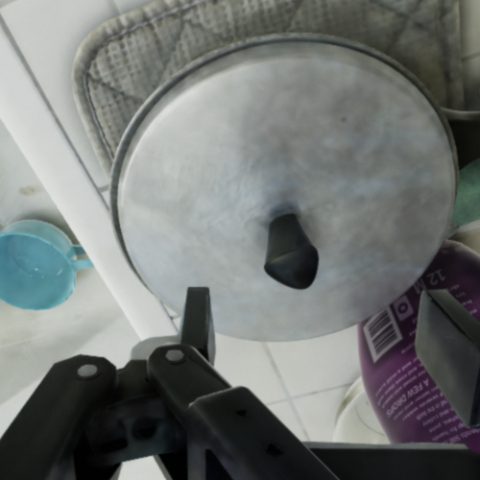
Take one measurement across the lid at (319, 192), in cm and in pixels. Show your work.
Physical span ≈ 15.0 cm
Edge pixels: (118, 192), (455, 192)
Span in pixels = 455 − 118 = 337 px
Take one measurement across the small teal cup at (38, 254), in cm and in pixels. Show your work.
Physical span ≈ 10.2 cm
Edge pixels: (2, 300), (60, 229)
Span in pixels = √((60 − 2)² + (300 − 229)²) = 92 px
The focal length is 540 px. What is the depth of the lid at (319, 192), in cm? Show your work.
Depth = focal length × physical span ÷ span in pixels = 540 × 15.0 ÷ 337 = 24.0 cm
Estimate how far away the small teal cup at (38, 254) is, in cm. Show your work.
Depth = focal length × physical span ÷ span in pixels = 540 × 10.2 ÷ 92 = 59.9 cm
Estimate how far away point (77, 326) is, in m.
0.643
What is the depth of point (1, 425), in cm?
56.7
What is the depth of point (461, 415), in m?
0.135
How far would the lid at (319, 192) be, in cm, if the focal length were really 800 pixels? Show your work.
Depth = focal length × physical span ÷ span in pixels = 800 × 15.0 ÷ 337 = 35.6 cm
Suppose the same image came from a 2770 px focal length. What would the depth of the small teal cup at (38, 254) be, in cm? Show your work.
Depth = focal length × physical span ÷ span in pixels = 2770 × 10.2 ÷ 92 = 307.1 cm
